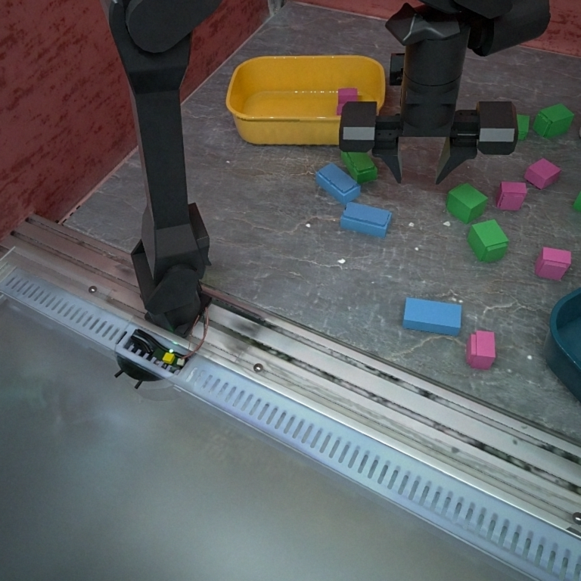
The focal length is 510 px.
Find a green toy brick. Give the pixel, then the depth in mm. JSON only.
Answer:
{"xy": [466, 204], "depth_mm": 684}

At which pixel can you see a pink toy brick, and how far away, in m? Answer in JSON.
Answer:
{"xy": [477, 353], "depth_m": 0.558}

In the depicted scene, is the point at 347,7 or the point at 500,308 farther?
the point at 347,7

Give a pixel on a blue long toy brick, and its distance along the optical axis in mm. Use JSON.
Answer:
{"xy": [349, 219], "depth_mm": 700}

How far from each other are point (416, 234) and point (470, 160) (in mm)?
173

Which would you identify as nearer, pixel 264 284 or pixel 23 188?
pixel 264 284

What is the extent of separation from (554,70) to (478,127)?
0.477 meters

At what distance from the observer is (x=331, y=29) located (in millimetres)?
1018

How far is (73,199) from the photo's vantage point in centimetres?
83.9

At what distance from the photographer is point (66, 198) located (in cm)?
82.6

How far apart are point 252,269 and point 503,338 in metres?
0.324

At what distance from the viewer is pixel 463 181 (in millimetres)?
752

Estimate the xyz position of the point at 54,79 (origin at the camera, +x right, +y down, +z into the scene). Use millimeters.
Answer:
(-333, -299, 725)

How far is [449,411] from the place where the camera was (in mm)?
556

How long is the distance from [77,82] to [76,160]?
11.7 centimetres

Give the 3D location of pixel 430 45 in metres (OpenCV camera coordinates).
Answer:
(0.125, -0.220, 0.460)

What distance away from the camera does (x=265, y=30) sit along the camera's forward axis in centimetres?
103.4

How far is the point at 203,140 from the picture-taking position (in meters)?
0.849

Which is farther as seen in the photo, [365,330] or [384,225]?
[384,225]

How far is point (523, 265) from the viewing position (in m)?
0.659
